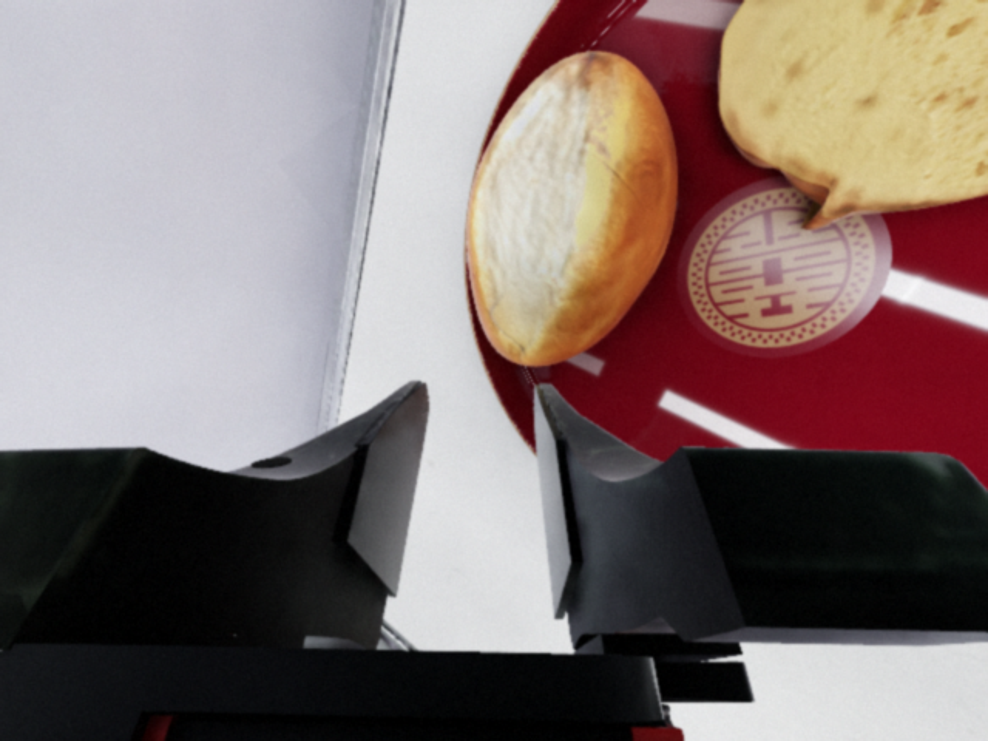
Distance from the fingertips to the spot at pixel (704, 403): 14.0 cm.
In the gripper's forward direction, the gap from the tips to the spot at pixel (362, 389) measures 11.4 cm.
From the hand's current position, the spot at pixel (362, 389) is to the left.
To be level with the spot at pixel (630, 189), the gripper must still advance 7.1 cm.
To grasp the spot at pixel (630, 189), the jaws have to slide right.
